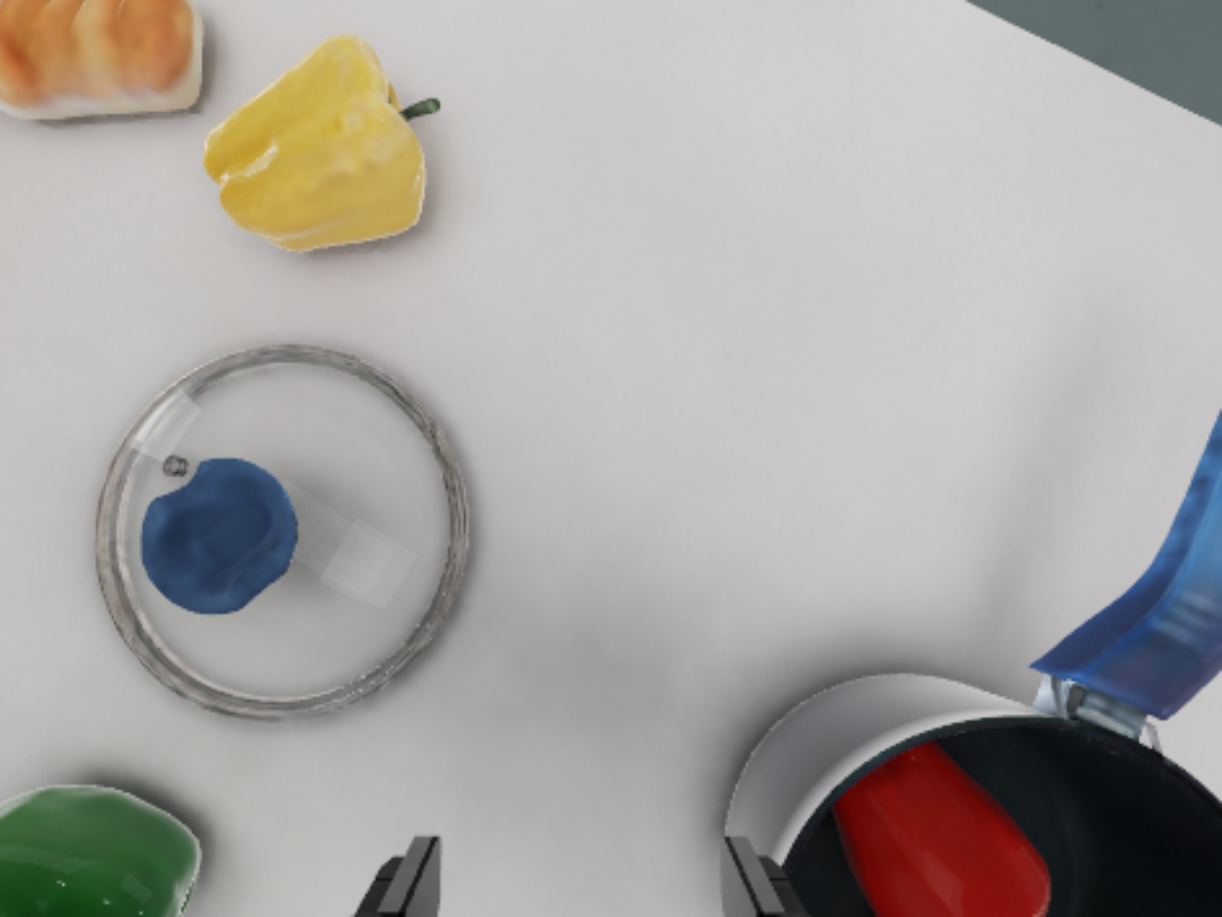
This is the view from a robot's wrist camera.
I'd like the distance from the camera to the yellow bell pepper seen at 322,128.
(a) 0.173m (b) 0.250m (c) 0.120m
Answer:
b
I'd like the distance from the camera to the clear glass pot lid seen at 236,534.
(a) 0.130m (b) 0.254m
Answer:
b
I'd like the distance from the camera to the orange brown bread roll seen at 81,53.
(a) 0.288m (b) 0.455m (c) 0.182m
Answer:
a
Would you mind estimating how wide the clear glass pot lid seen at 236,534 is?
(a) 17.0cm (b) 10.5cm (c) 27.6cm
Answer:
a
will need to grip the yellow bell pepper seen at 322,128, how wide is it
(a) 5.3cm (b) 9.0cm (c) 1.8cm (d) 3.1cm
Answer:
b
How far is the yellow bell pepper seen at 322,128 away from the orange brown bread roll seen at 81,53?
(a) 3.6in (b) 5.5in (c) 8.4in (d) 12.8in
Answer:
b
